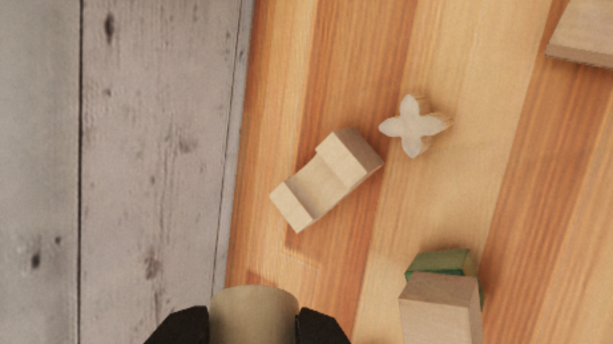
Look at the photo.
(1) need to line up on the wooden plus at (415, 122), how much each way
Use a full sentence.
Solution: To center the wooden plus at (415, 122) on the tool axis, the gripper moves 7.5 cm right and 5.1 cm up.
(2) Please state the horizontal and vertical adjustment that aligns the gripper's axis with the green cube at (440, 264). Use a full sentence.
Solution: It's 8.9 cm right and 2.0 cm down in the gripper's frame.
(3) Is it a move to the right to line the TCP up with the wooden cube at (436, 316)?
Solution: Yes.
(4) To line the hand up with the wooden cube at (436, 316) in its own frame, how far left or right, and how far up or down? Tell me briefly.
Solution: Shift 7.4 cm right and 2.5 cm down.
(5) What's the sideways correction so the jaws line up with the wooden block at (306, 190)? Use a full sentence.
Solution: The left/right displacement of the wooden block at (306, 190) relative to the tool tip is 2.4 cm right.
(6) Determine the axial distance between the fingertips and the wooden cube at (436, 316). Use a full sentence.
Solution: In the pointing direction, the distance still to close between the jaws and the wooden cube at (436, 316) is 4.6 cm.
